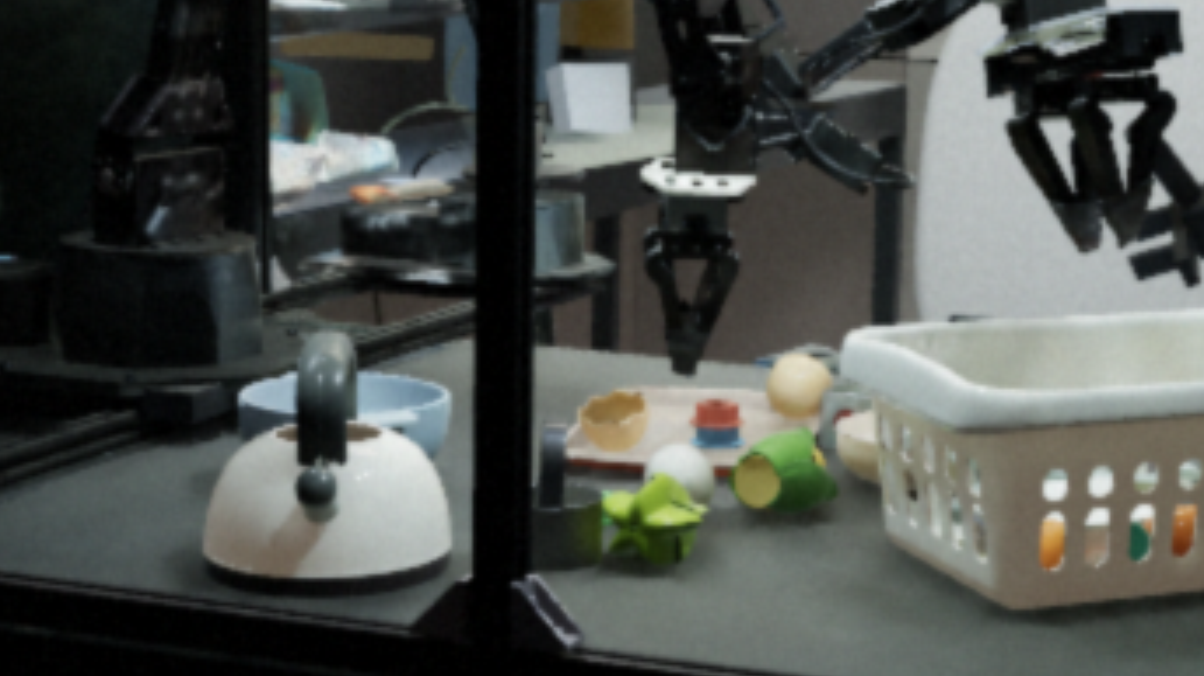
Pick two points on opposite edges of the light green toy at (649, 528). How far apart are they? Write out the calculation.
Physical size ~ 4.6 cm
Edge pixels: (618, 490), (674, 558)
Apparent size = sqrt((674 - 618)**2 + (558 - 490)**2) = 88 px
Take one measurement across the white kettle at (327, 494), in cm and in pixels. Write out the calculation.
Physical size ~ 13.1 cm
Edge pixels: (327, 332), (327, 598)
Apparent size = 598 - 332 = 266 px
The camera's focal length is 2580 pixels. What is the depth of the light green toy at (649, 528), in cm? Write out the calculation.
Depth = focal length * physical size / apparent size = 2580 * 4.6 / 88 = 134.9 cm
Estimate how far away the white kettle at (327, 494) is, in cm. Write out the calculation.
Depth = focal length * physical size / apparent size = 2580 * 13.1 / 266 = 127.1 cm
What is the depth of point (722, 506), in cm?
147.2
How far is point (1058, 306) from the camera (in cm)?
244.6
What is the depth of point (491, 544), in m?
1.132
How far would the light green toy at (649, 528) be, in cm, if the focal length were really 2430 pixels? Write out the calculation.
Depth = focal length * physical size / apparent size = 2430 * 4.6 / 88 = 127.0 cm
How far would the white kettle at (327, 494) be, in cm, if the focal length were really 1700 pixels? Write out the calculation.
Depth = focal length * physical size / apparent size = 1700 * 13.1 / 266 = 83.7 cm
